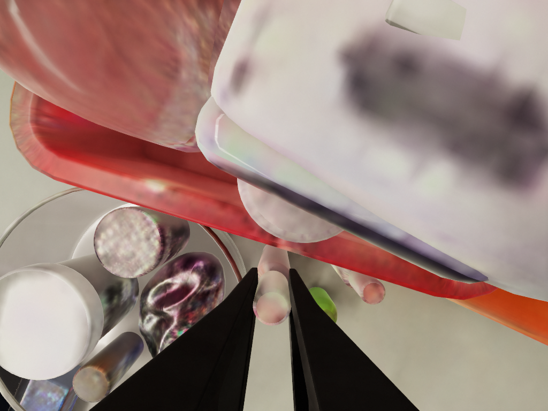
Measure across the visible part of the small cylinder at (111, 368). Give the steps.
True size ~ 2.9 cm
Endpoints: (97, 352), (120, 379)
Apparent size = sqrt((120 - 97)**2 + (379 - 352)**2) = 35 px
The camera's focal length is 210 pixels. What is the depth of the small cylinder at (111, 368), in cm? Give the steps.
Distance from the camera = focal length * true size / apparent size = 210 * 2.9 / 35 = 17.4 cm
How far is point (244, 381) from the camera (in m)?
0.080
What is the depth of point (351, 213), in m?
0.038
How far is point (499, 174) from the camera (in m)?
0.029
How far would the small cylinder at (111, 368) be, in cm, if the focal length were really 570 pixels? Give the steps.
Distance from the camera = focal length * true size / apparent size = 570 * 2.9 / 35 = 47.2 cm
